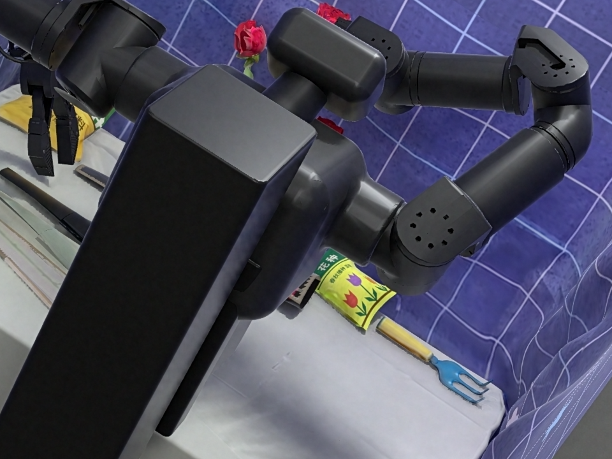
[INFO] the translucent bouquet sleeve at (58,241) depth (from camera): 8 ft
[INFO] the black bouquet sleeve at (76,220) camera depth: 8 ft
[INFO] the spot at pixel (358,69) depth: 6 ft
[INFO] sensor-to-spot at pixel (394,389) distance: 8 ft
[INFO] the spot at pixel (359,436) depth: 8 ft
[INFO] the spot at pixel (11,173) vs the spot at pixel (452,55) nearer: The spot at pixel (452,55)
